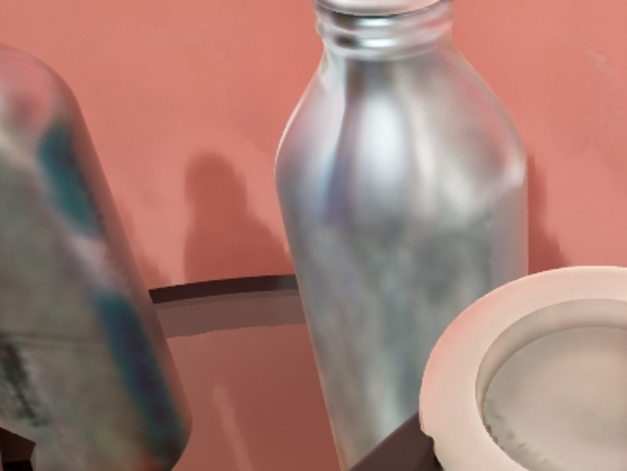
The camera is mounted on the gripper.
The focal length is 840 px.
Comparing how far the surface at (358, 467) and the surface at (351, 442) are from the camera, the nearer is the surface at (358, 467).
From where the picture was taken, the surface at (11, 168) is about 26.0 cm away.
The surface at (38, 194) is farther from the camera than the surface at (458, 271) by 6.3 cm.
